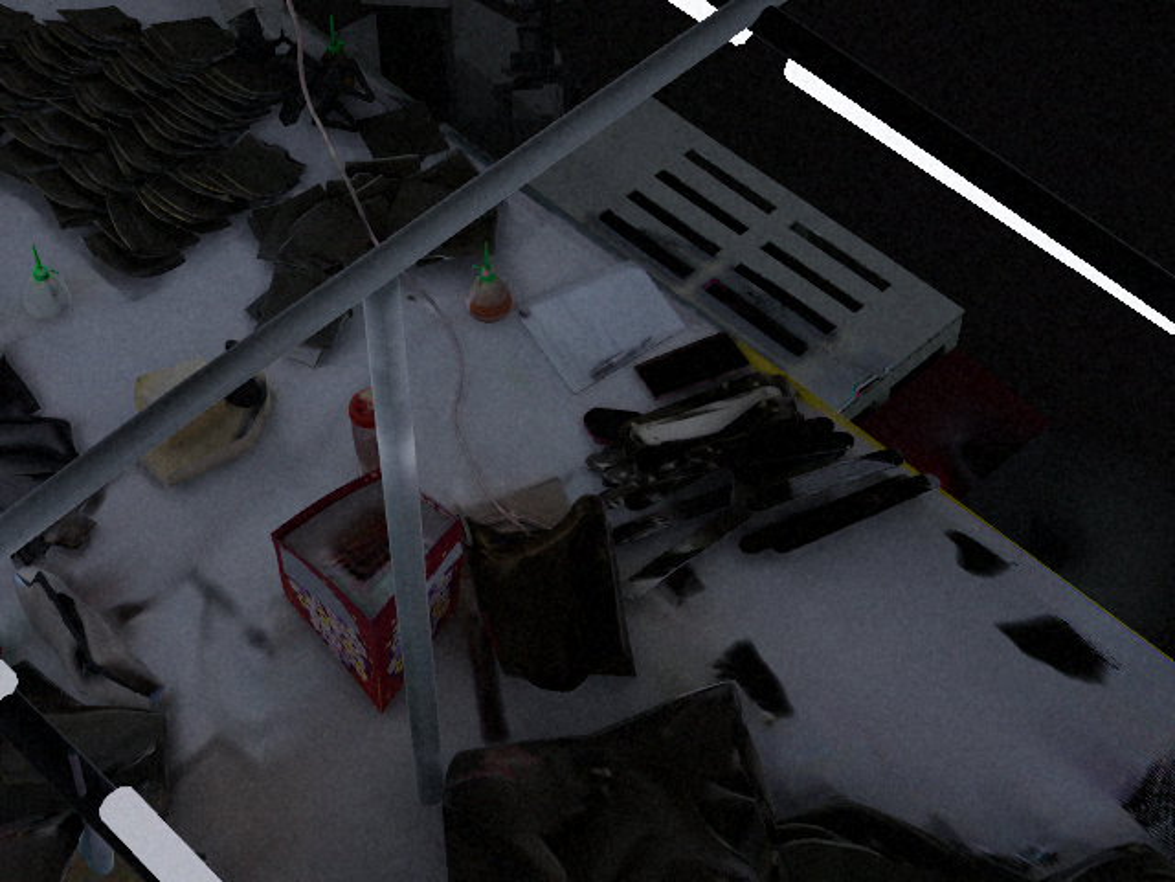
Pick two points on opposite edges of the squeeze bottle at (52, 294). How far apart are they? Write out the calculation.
Physical size: about 7.4 cm
Endpoints: (23, 302), (69, 290)
Size in pixels = sqrt((69 - 23)^2 + (302 - 290)^2) = 48 px
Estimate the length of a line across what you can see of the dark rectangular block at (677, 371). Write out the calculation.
Physical size: about 16.9 cm
Endpoints: (642, 384), (739, 349)
Size in pixels = sqrt((739 - 642)^2 + (384 - 349)^2) = 103 px
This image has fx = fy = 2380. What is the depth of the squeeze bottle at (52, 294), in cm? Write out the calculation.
Distance = focal length * physical size / size in pixels = 2380 * 7.4 / 48 = 366.9 cm
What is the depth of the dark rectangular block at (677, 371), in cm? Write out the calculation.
Distance = focal length * physical size / size in pixels = 2380 * 16.9 / 103 = 390.5 cm
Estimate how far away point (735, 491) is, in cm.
350.9
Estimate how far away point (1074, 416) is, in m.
4.66
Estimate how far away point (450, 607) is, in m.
3.45
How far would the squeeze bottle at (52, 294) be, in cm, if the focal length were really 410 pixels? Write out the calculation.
Distance = focal length * physical size / size in pixels = 410 * 7.4 / 48 = 63.2 cm
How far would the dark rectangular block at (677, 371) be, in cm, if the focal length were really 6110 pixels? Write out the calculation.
Distance = focal length * physical size / size in pixels = 6110 * 16.9 / 103 = 1002.5 cm
